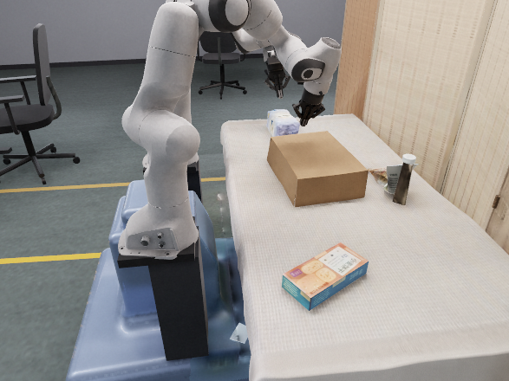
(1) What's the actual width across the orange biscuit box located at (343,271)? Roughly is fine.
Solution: 10 cm
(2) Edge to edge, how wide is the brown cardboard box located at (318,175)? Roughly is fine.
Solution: 32 cm
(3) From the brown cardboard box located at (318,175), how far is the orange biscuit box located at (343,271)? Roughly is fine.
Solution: 38 cm
